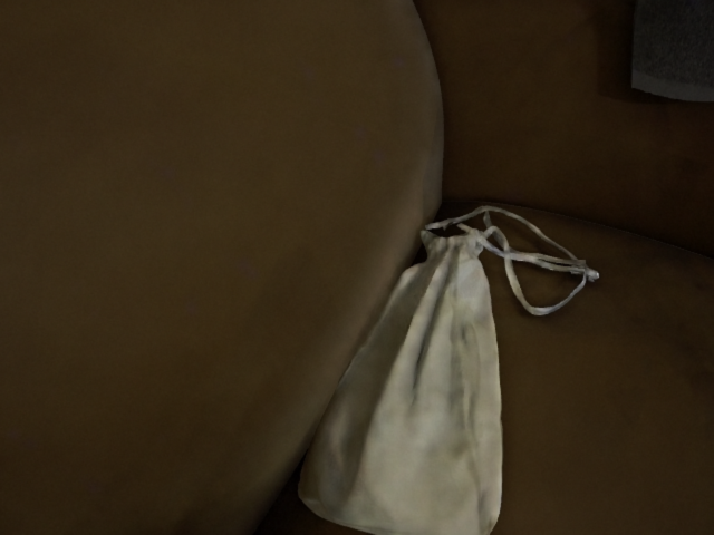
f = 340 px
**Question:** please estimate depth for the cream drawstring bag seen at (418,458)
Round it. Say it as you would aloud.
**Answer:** eighteen centimetres

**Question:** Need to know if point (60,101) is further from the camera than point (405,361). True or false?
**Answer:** false

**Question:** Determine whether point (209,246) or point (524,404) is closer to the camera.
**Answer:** point (209,246)

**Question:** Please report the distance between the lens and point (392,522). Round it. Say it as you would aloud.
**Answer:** fifteen centimetres

